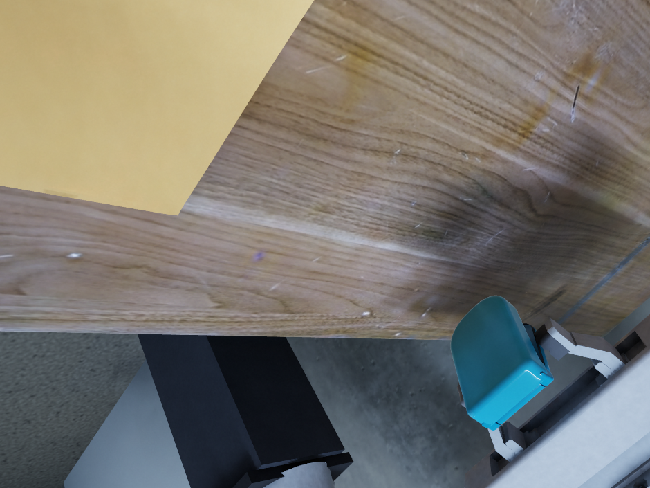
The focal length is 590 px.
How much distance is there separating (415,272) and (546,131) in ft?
0.518

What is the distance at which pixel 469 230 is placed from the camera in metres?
0.509

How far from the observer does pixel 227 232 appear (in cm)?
36.7

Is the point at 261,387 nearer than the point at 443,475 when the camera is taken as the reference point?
Yes

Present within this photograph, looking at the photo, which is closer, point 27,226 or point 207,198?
point 27,226

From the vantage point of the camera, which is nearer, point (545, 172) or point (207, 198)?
point (207, 198)

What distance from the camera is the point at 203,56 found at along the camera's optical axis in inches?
10.65

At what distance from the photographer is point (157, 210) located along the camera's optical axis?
32.2cm

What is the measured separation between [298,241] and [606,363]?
21.0 cm

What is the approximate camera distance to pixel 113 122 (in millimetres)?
273

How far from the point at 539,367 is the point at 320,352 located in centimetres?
111.5

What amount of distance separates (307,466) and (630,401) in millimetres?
446

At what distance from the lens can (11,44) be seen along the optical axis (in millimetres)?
229

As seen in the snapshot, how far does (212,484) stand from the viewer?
0.737m

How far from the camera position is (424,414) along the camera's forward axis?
120.4 centimetres

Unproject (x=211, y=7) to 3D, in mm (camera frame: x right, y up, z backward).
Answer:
(-49, 102, -256)

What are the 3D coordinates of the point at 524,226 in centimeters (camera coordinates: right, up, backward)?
(18.7, 1.6, -55.4)

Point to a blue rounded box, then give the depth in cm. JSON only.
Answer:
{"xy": [505, 352], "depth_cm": 35.3}
